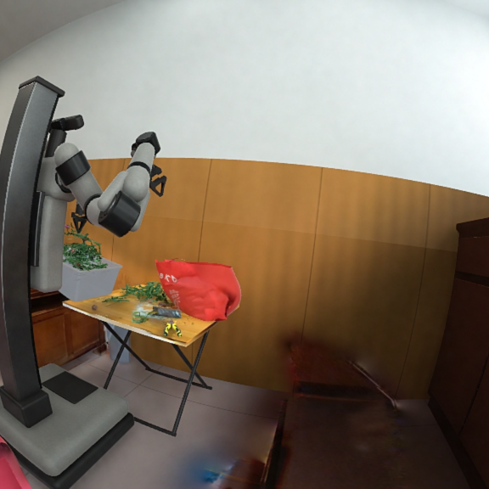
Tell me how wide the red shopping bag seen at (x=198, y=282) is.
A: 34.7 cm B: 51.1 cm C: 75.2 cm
A
